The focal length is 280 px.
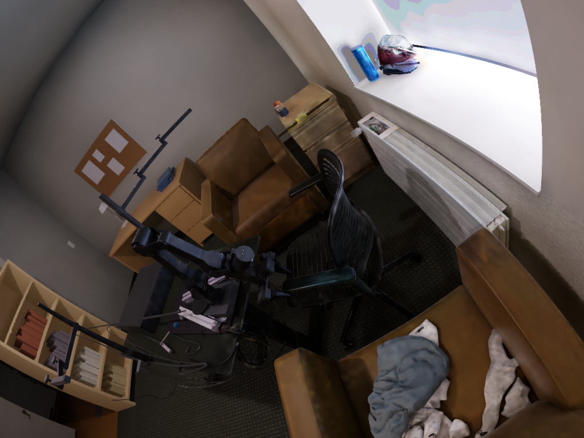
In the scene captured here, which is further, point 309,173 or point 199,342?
point 309,173

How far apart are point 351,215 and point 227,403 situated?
1.549m

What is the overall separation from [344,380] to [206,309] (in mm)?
593

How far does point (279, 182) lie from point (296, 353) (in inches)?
56.05

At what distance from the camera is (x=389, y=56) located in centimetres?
120.2

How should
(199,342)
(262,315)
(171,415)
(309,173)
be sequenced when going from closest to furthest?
1. (199,342)
2. (262,315)
3. (171,415)
4. (309,173)

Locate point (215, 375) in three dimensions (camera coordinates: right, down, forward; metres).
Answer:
(-0.538, 1.099, 1.698)

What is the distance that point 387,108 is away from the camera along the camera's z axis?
4.246 ft

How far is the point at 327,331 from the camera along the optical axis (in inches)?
60.72

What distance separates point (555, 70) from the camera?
0.902 ft

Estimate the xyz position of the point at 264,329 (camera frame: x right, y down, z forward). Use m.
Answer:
(-0.118, 0.482, 1.145)

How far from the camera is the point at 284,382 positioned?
75.2 centimetres

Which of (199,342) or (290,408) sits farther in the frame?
(199,342)

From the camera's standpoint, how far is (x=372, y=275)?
1.073 metres

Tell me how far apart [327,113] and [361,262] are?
3.828 ft

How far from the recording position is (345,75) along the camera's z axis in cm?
151.7

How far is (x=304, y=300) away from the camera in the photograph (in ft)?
3.877
